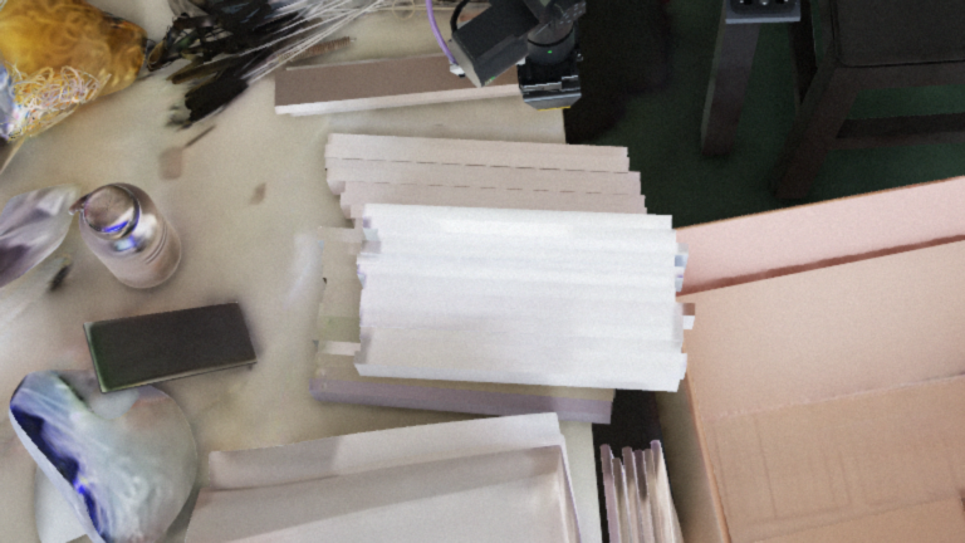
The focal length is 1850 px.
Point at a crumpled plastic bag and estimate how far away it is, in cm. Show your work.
Pixel: (96, 474)
Edges: (31, 456), (197, 456)
Size in the image = 197 − 31 = 166 px
Real size ≈ 16.8 cm
Depth = focal length × real size ÷ size in the image = 1850 × 16.8 ÷ 166 = 187.2 cm
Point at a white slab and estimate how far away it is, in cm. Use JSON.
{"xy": [524, 243], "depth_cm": 185.6}
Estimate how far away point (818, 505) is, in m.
2.20
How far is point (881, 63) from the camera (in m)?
2.30
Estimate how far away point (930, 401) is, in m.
2.22
